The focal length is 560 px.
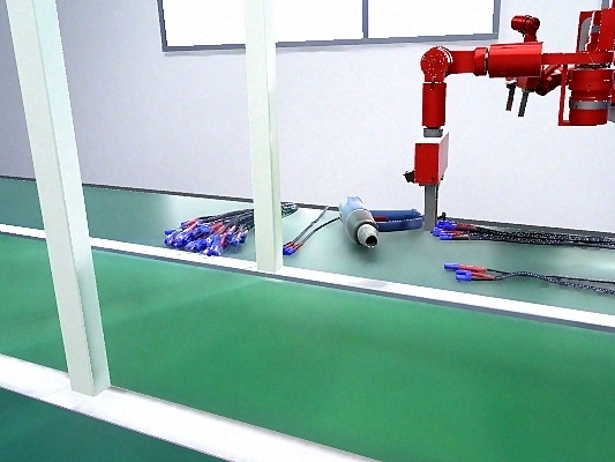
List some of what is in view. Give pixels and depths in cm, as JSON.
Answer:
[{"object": "blue heat gun", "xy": [366, 230], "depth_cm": 102.2}]

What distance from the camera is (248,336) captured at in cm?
79.8

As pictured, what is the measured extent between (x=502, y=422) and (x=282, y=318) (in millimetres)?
366

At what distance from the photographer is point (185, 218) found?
4.492 feet

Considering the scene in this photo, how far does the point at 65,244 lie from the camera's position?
606 millimetres

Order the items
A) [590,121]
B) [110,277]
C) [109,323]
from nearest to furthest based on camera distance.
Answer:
[109,323] < [590,121] < [110,277]

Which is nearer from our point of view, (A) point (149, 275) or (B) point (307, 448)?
(B) point (307, 448)

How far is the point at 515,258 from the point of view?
1029 millimetres

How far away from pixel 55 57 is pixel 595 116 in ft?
2.706

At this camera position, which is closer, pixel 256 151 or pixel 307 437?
pixel 307 437

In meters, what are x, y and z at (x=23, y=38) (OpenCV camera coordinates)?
(-0.277, -0.187, 0.551)

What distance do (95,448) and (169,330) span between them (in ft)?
0.874

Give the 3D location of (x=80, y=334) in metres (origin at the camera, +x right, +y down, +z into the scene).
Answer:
(-0.256, 0.117, 0.636)

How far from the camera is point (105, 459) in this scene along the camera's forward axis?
0.554 meters

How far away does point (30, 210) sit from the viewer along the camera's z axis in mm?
1500

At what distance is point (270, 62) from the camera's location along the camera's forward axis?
911 millimetres

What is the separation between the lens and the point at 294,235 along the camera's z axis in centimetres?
121.4

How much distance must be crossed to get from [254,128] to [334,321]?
0.352m
